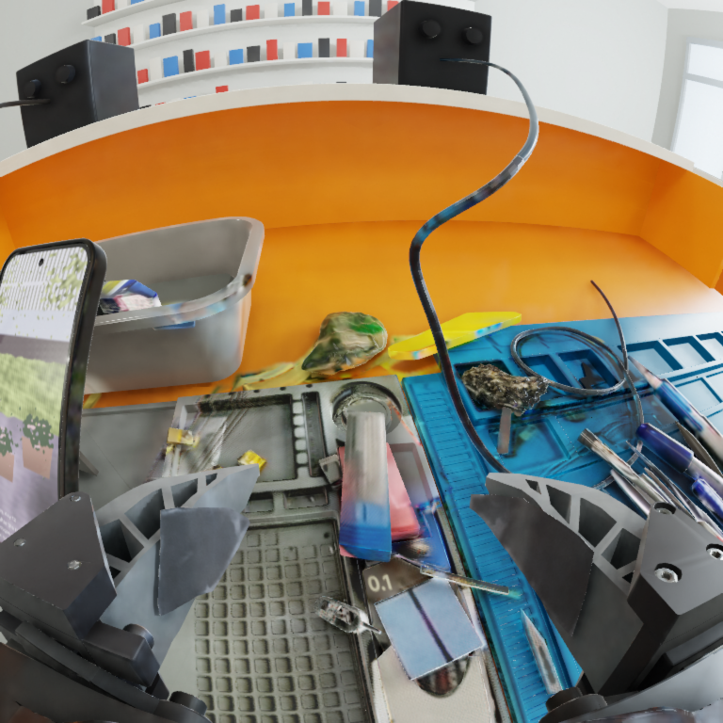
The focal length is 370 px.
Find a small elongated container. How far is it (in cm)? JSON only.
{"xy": [372, 534], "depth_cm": 12.8}
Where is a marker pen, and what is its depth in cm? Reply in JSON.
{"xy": [681, 463], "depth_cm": 15.4}
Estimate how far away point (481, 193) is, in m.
0.090
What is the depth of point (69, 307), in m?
0.113
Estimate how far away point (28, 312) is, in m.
0.115
